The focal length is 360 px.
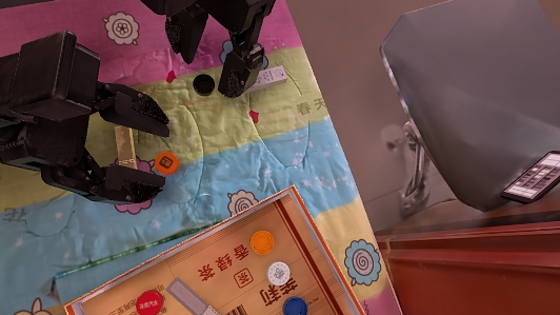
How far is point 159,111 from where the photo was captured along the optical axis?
1.466 ft

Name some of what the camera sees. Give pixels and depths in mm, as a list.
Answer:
- blue bottle cap (296, 311): 468 mm
- grey furniture (484, 110): 738 mm
- lip gloss (193, 307): 434 mm
- orange bottle cap (166, 158): 483 mm
- small display screen (526, 188): 637 mm

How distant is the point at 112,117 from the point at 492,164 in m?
0.688

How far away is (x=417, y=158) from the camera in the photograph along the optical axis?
1.028 m

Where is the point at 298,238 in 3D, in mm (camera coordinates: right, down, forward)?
(26, 113, 494)

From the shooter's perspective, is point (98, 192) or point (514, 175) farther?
point (514, 175)

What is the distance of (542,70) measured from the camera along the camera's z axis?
31.02 inches

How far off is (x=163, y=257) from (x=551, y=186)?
0.643 m

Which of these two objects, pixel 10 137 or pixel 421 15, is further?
pixel 421 15

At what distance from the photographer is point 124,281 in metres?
0.446

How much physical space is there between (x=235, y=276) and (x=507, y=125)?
63.8cm

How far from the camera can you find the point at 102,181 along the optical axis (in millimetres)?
367

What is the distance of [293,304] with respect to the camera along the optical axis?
18.48 inches

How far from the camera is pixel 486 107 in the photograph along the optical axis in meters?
0.740

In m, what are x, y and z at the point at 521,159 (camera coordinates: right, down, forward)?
(0.497, 0.005, 0.721)

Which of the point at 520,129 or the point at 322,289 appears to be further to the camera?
the point at 520,129

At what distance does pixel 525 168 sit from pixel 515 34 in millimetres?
313

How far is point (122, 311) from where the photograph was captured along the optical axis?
1.437 feet
